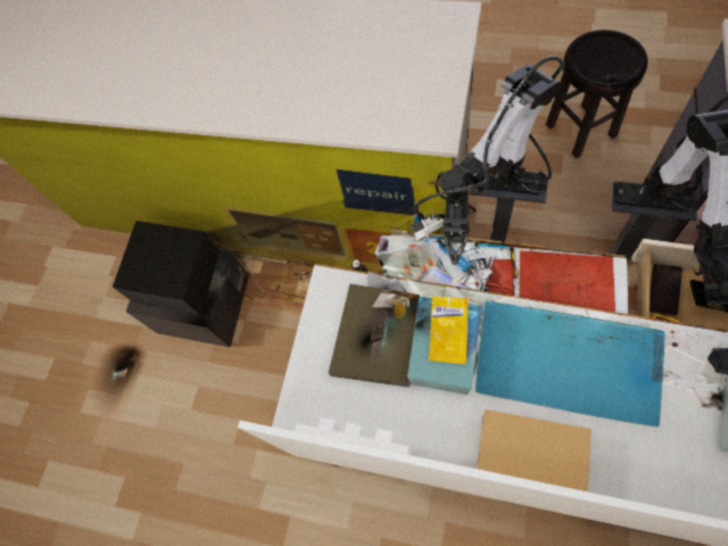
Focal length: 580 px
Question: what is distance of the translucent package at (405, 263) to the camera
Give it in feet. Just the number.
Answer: 5

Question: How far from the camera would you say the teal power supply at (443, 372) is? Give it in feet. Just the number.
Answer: 5

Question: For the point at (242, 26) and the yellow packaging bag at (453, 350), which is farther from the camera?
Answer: point at (242, 26)

